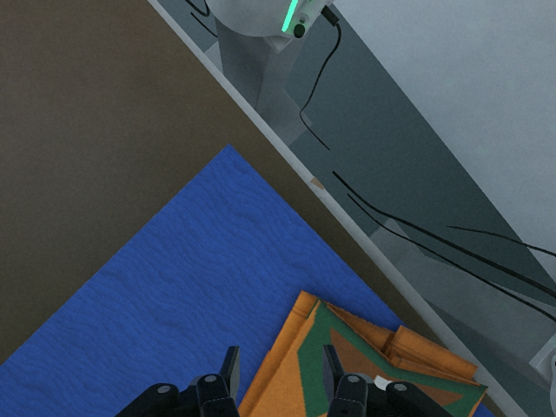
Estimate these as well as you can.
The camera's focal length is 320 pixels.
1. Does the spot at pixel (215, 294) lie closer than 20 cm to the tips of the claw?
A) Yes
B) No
A
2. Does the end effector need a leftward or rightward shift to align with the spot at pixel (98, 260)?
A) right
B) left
B
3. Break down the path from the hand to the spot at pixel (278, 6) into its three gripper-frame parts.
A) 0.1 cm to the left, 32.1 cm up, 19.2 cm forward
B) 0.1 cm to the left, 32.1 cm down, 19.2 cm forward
A
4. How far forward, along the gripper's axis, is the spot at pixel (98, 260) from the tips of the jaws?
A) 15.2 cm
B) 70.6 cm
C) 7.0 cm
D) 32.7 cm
A
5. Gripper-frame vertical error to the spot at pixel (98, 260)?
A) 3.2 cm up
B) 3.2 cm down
A
